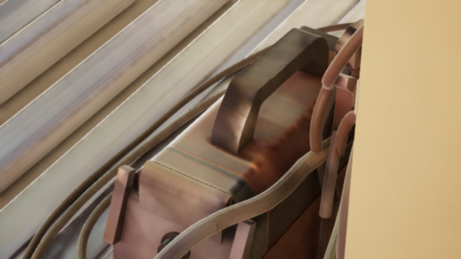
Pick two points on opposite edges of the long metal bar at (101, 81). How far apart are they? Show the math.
Physical span ≈ 5.6 cm
Opposite edges: (83, 59), (114, 96)
Span in pixels = √((114 - 83)² + (96 - 59)²) = 48 px
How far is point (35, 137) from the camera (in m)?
1.24
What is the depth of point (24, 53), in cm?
132.4
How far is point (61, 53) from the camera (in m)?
1.38
